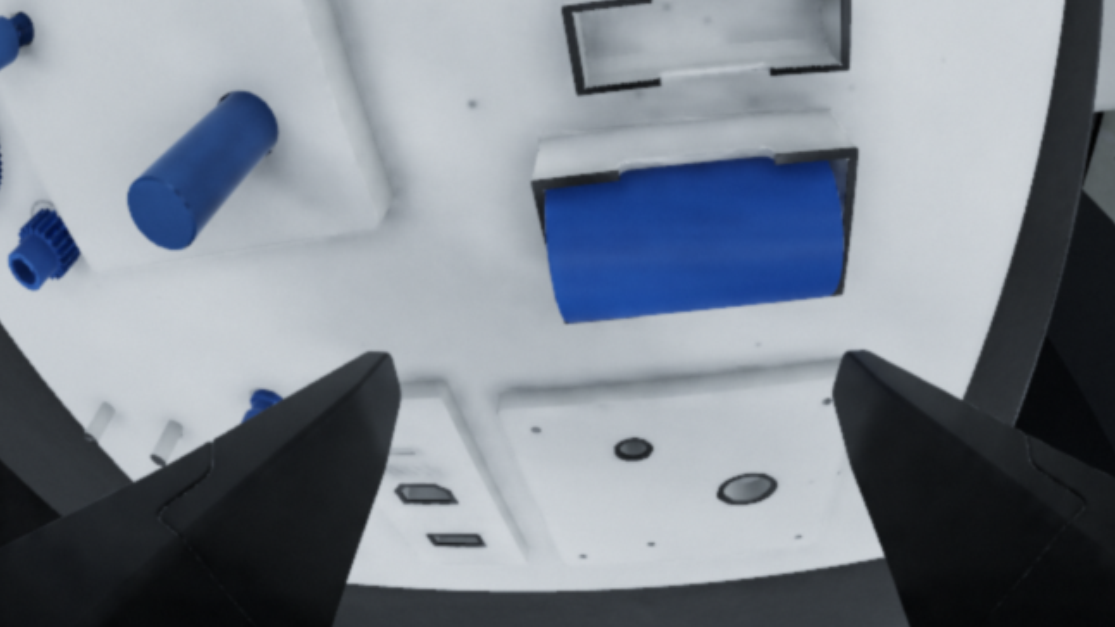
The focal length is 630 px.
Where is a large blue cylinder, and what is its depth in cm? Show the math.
Location: (772, 217)
Opposite edges: (546, 251), (842, 222)
Apparent span = sqrt((842 - 546)^2 + (251 - 222)^2) = 297 px
Real span: about 5.8 cm
Depth = focal length * real span / apparent span = 630 * 5.8 / 297 = 12.3 cm
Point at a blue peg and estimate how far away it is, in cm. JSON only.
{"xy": [168, 205], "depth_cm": 9.1}
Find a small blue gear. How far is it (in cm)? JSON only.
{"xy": [42, 259], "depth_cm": 14.3}
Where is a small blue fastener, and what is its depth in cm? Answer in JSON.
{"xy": [4, 47], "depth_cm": 9.2}
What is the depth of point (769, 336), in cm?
17.5
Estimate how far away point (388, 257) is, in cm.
16.0
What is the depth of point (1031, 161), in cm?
13.7
